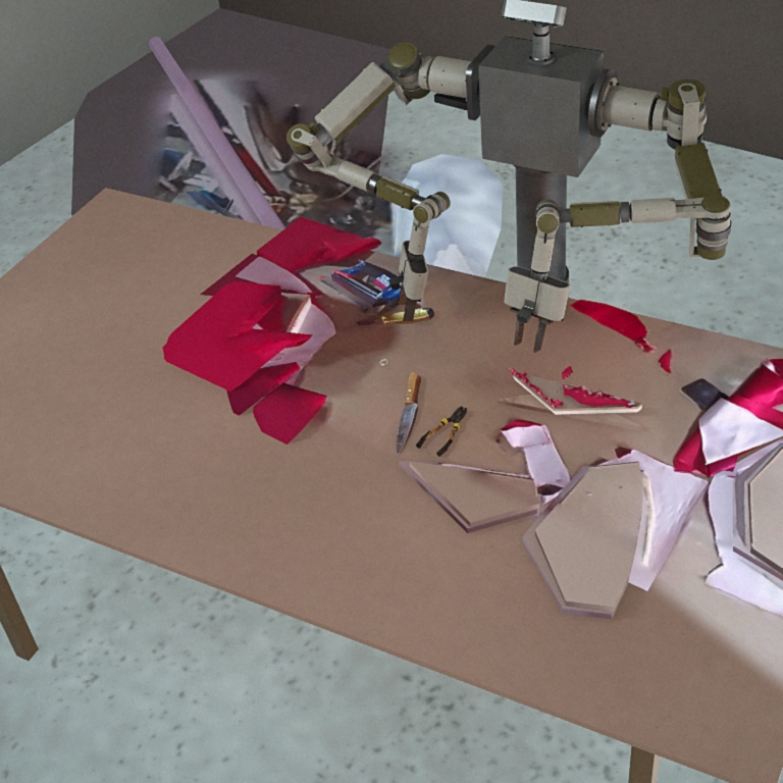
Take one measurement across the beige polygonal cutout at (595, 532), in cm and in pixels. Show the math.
True size ≈ 21.4 cm
Endpoints: (538, 526), (638, 538)
Apparent size = √((638 - 538)² + (538 - 526)²) = 101 px
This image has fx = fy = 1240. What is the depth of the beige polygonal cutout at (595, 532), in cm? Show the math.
Distance from the camera = focal length × true size / apparent size = 1240 × 21.4 / 101 = 262.7 cm
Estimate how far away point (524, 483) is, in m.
2.804
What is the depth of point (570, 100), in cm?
302.1
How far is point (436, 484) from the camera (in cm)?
282.4
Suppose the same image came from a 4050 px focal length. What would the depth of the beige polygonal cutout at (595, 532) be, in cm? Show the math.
Distance from the camera = focal length × true size / apparent size = 4050 × 21.4 / 101 = 858.1 cm
